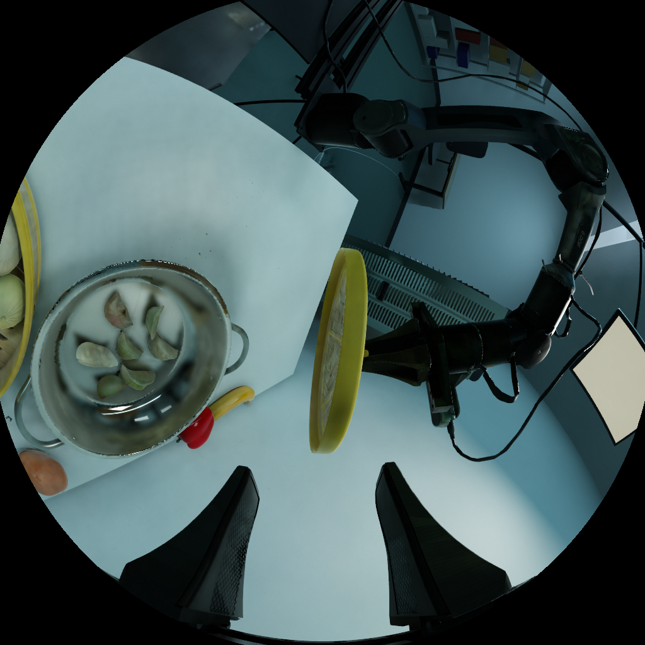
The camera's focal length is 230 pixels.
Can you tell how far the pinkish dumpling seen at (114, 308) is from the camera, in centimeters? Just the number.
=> 18.2
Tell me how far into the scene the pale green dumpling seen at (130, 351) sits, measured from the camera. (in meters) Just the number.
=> 0.213
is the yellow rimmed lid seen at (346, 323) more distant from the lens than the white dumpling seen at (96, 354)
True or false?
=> False
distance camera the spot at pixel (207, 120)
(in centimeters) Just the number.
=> 16.9
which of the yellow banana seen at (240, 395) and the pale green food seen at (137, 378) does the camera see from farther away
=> yellow banana
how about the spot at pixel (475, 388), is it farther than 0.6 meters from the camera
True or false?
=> True
